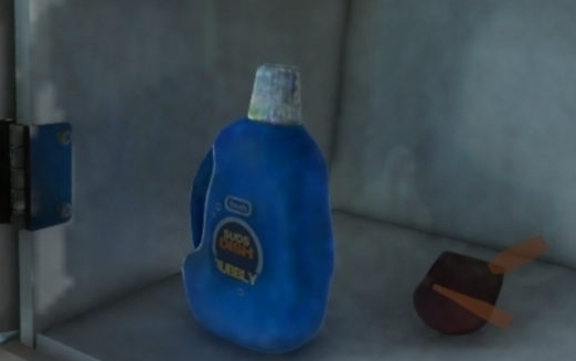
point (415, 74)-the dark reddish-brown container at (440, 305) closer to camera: The dark reddish-brown container at (440, 305).
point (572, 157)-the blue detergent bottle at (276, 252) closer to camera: The blue detergent bottle at (276, 252).
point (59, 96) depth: 28.1 cm.
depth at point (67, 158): 29.0 cm.
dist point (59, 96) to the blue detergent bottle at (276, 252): 11.4 cm.
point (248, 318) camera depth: 28.4 cm.
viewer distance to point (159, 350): 28.8 cm.
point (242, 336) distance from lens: 28.8 cm.
